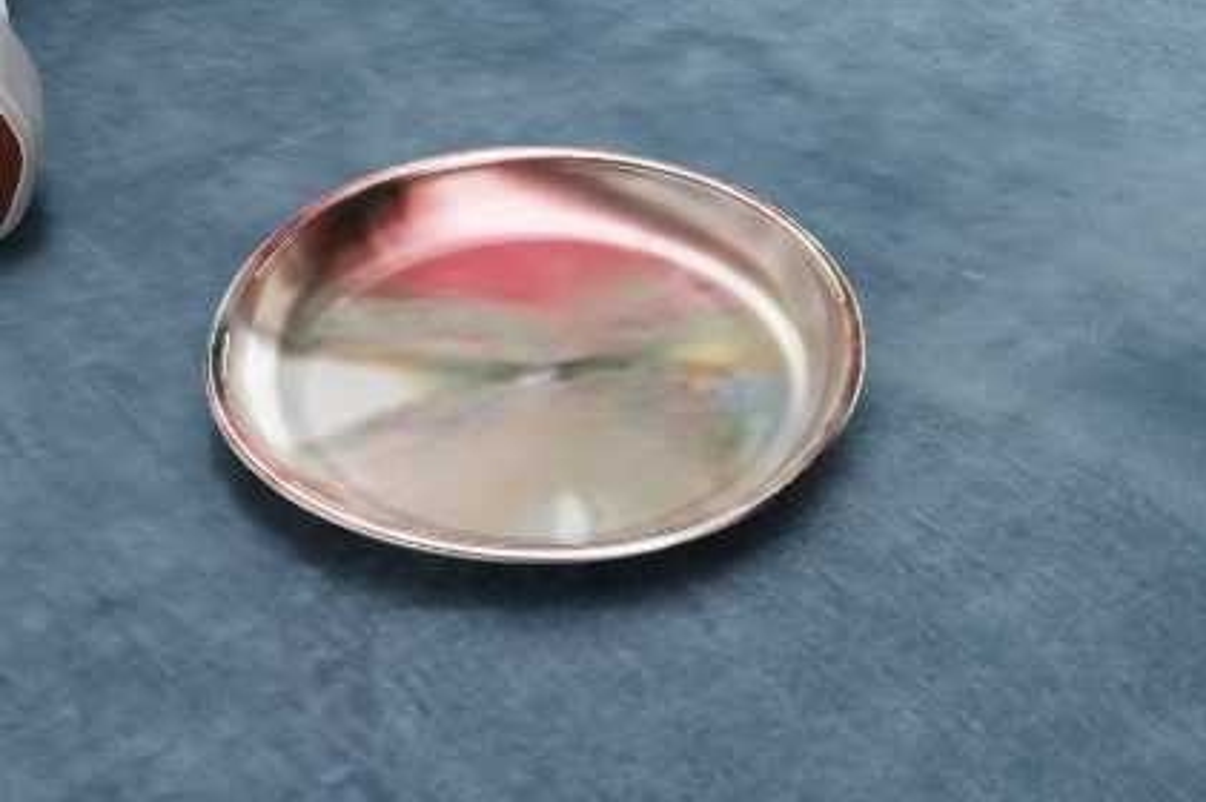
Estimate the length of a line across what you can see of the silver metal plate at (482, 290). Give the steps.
True size ≈ 13.1 cm
Opposite edges: (204, 355), (864, 355)
Size in pixels = 864 - 204 = 660 px
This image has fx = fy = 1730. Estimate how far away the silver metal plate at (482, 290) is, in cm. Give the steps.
Depth = focal length · true size / size in pixels = 1730 · 13.1 / 660 = 34.3 cm
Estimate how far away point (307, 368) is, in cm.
35.7
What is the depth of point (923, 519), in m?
0.332
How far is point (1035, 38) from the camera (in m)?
0.493
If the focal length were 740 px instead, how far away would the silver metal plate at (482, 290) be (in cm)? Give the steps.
Depth = focal length · true size / size in pixels = 740 · 13.1 / 660 = 14.7 cm
